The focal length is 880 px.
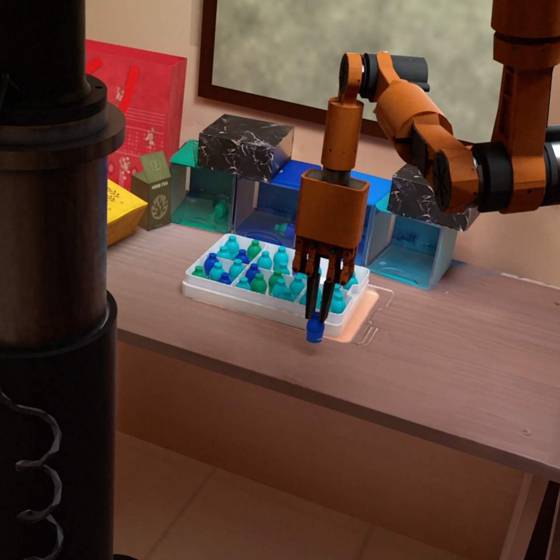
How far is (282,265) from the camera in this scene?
1.372m

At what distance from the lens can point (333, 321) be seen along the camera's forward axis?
4.185 feet

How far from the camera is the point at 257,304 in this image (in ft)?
4.275

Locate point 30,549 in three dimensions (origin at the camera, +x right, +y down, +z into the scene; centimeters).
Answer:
(-23.2, 25.1, 82.0)

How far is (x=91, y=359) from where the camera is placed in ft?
2.489

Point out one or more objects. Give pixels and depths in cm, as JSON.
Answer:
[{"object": "black marble box", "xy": [234, 148], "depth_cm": 146.2}, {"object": "olive box", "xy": [155, 195], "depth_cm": 150.5}, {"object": "small blue cylinder", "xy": [311, 333], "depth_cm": 120.7}]

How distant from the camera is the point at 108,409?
814 mm

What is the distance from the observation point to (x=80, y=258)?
0.717 m

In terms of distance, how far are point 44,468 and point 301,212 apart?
50.9 cm

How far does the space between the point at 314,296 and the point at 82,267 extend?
513 millimetres

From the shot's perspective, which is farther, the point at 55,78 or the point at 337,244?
the point at 337,244

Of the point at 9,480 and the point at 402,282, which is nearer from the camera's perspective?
the point at 9,480

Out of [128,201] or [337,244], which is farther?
[128,201]

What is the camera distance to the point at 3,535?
0.811m

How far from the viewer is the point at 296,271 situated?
117.2 centimetres

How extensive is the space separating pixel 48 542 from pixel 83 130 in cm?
39.6

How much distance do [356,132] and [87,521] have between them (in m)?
0.545

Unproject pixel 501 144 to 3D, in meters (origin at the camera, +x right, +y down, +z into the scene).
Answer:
(0.197, -0.120, 0.781)
